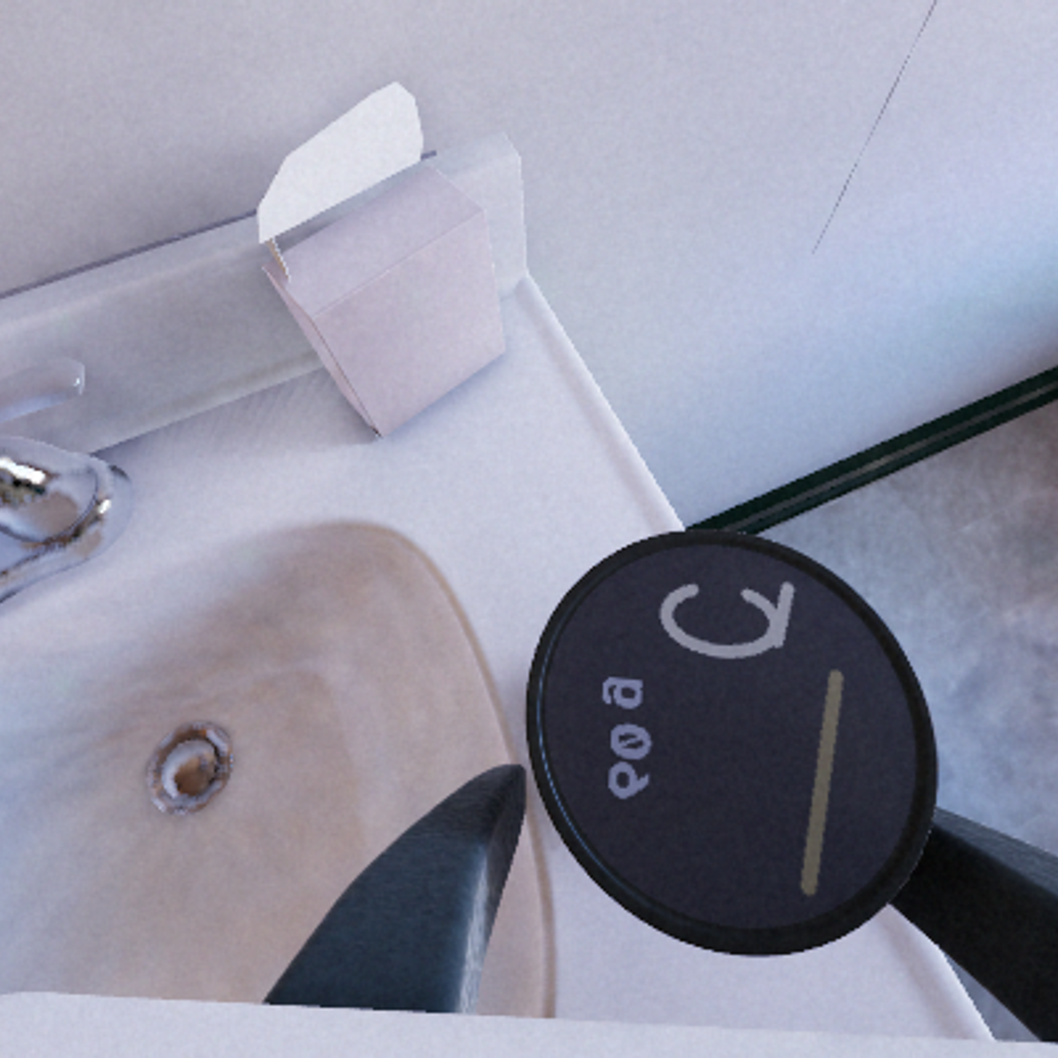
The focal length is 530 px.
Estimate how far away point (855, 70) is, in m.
0.307
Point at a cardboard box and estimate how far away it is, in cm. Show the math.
Position in the image: (382, 284)
Edge pixels: (296, 317), (475, 202)
Apparent size = √((475 - 296)² + (317 - 202)²) = 213 px
Physical size ≈ 8.5 cm
Depth = focal length · physical size / apparent size = 530 · 8.5 / 213 = 21.2 cm
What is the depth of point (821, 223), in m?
0.410
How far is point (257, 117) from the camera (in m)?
0.213
